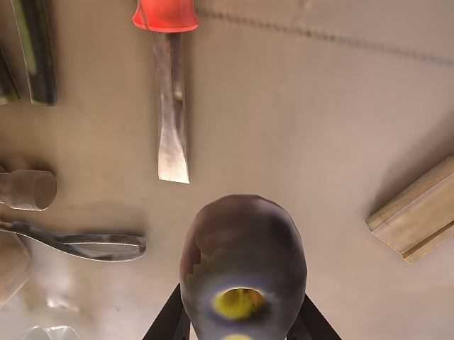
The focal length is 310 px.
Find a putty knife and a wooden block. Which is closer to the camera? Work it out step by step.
Putty knife: pixel (245, 268), depth ≈ 6.1 cm
Wooden block: pixel (407, 207), depth ≈ 20.0 cm
Depths: 6.1 < 20.0
Closer: putty knife
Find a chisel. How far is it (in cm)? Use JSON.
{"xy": [171, 106], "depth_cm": 18.4}
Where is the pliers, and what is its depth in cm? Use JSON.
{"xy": [30, 18], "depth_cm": 17.4}
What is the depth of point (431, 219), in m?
0.201
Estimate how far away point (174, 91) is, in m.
0.179
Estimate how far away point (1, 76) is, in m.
0.196
